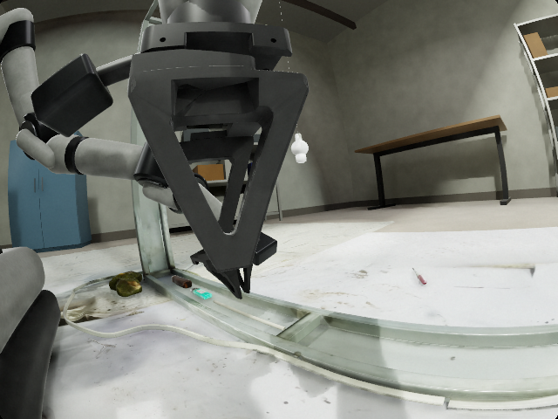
depth order the long thin strip at (370, 388) vs the point at (486, 236) - farther = The point at (486, 236)
est. distance the point at (259, 310) to the long thin strip at (370, 388) = 11.8 inches
the point at (169, 374) distance from the point at (391, 270) = 22.6 inches
the point at (391, 270) camera distance = 23.3 inches
the point at (55, 355) depth from viewpoint = 8.8 inches
camera depth of the point at (397, 406) = 6.4 inches
camera proximity the point at (169, 374) vs the point at (259, 310) = The point at (169, 374)
depth reading for the point at (395, 363) = 9.0 inches
